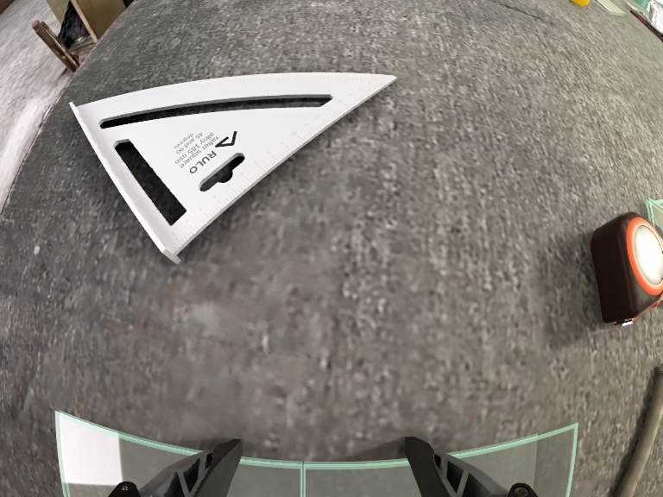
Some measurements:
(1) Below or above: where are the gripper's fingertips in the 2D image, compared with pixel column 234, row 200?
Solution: below
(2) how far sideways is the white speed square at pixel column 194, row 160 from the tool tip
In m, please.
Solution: left: 0.077 metres
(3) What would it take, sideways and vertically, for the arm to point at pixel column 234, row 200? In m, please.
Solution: left: 0.048 metres, then up: 0.124 metres
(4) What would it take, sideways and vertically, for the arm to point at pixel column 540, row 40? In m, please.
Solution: right: 0.236 metres, then up: 0.326 metres
